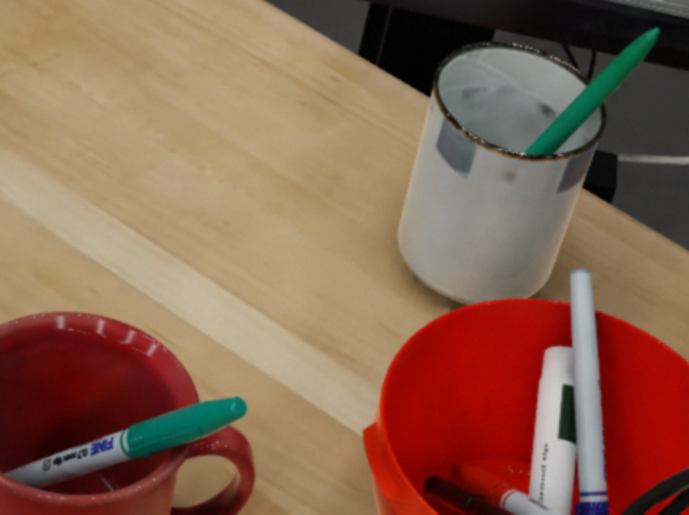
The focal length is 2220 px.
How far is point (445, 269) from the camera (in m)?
0.947
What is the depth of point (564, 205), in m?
0.929
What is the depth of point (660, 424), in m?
0.864
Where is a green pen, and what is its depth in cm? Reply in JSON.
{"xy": [618, 75], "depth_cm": 91.4}
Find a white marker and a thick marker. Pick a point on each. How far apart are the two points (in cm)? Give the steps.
White marker: at (587, 424), depth ≈ 84.1 cm
Thick marker: at (549, 463), depth ≈ 83.8 cm
Offset in the image plane ≈ 2.0 cm
Depth offset = 84.1 - 83.8 = 0.3 cm
Distance = sqrt(offset in the image plane^2 + depth offset^2) = sqrt(2.0^2 + 0.3^2) = 2.0 cm
